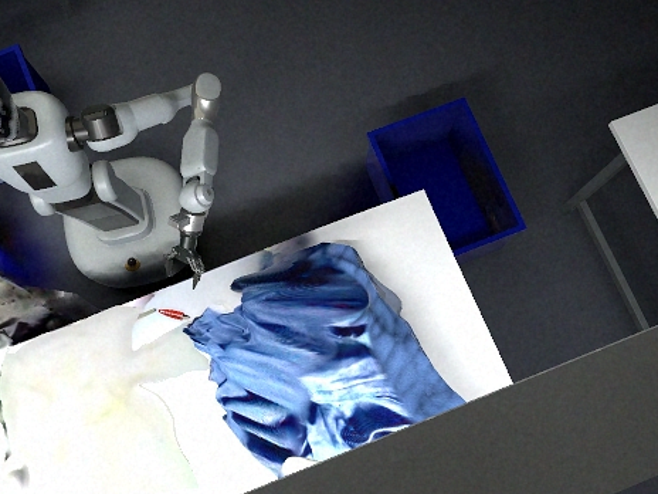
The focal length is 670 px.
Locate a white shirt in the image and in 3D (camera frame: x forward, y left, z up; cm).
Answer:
[95, 447], at (207.0, 73.5, -63.2)

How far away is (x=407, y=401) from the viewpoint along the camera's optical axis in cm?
200.2

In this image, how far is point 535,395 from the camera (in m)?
0.823

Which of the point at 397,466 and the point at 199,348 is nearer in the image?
the point at 397,466

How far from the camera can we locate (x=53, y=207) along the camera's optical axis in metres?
2.271

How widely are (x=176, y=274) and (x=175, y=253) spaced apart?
3.696ft

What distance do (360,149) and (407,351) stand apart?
59.02 inches

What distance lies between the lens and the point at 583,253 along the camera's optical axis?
10.414ft

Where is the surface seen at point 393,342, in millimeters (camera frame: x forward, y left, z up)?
(2052, -199, -296)

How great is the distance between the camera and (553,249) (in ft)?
10.428

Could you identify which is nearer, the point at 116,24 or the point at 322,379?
the point at 322,379

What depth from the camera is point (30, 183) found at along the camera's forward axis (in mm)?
1963

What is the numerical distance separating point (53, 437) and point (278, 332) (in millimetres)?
785

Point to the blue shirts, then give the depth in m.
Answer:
(341, 269), 2.201 m

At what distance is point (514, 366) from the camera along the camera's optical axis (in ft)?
9.963

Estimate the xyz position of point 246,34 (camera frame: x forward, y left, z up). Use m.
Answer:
(3.459, 0.426, 1.088)

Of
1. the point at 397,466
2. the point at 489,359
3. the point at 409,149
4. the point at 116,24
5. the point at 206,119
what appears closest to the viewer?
the point at 397,466

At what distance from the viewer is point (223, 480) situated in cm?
208.1

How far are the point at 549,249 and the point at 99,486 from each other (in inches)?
87.20
